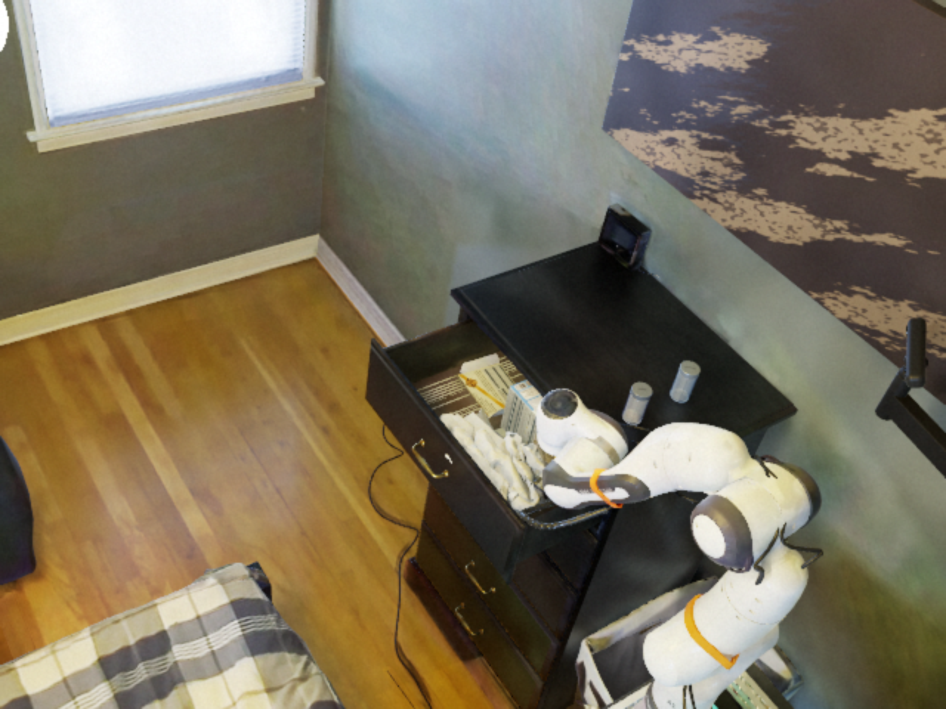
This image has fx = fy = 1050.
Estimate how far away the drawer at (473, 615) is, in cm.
308.7
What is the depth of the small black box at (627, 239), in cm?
266.5
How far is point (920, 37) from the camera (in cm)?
179.5
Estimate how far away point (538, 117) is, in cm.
283.1
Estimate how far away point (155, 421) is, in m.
3.592
